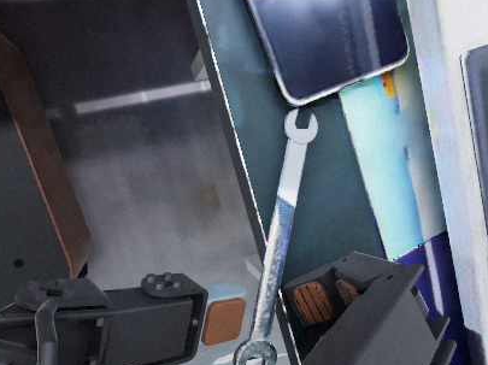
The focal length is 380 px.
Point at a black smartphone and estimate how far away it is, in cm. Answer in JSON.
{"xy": [319, 42], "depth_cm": 16.8}
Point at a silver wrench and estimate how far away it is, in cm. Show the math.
Location: (297, 158)
Edge pixels: (254, 358), (303, 128)
Span in the image = √((303 - 254)² + (358 - 128)²) = 235 px
Real span ≈ 11.0 cm
Depth = focal length × real span / span in the image = 380 × 11.0 / 235 = 17.8 cm
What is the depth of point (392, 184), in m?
0.198
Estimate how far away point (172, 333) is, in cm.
14.1
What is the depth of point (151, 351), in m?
0.137
